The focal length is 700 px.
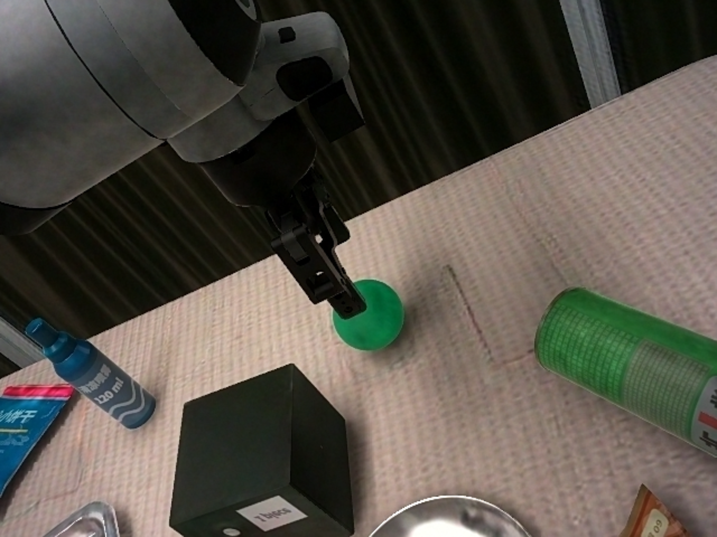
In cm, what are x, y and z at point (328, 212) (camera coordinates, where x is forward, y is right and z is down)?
(57.1, -2.4, -4.6)

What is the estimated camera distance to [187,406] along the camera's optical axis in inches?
21.66

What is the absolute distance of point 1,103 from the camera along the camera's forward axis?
0.959 ft

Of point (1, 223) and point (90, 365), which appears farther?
point (90, 365)

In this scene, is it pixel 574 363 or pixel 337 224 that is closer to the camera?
pixel 574 363

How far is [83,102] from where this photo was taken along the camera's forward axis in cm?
29.6

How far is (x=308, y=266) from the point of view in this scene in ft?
1.508

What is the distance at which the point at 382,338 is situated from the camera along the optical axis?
1.911 feet

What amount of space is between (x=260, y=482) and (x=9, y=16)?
31.5 centimetres

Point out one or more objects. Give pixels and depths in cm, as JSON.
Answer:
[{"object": "green chips can", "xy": [568, 340], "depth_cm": 46.1}, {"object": "blue bottle", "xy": [131, 414], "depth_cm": 67.9}]

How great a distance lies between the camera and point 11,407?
775 mm

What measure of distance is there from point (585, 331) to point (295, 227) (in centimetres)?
20.1

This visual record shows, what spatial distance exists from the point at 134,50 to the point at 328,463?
1.098 feet

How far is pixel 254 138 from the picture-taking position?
1.420ft

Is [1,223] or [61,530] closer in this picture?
[1,223]

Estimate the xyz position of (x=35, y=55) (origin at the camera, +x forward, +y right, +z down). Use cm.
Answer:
(28.8, -13.4, -8.8)

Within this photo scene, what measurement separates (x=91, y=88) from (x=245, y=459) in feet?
0.937

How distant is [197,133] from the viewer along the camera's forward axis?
41.8 cm
